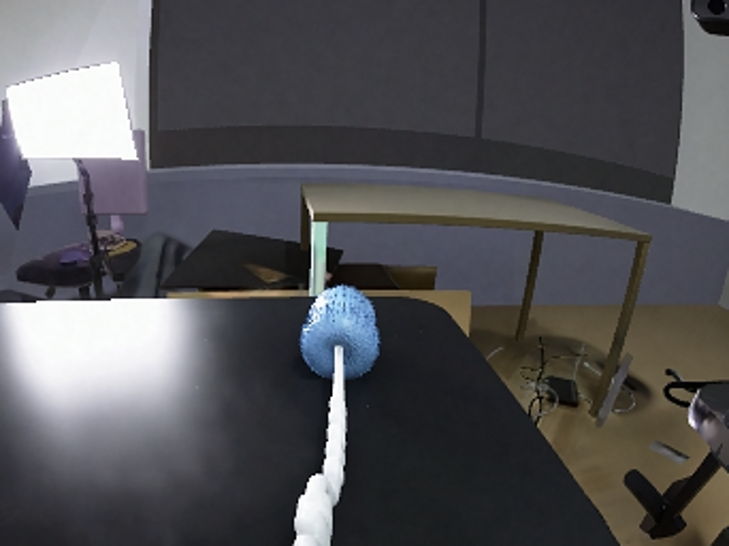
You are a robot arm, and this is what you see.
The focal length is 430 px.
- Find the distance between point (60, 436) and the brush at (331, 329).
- That's roughly 19.9cm.
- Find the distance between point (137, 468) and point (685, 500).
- That's roughly 46.1cm.
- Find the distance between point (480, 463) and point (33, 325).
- That's roughly 43.9cm.
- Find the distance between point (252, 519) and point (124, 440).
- That's roughly 10.3cm.
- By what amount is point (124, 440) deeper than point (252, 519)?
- About 4.1cm.
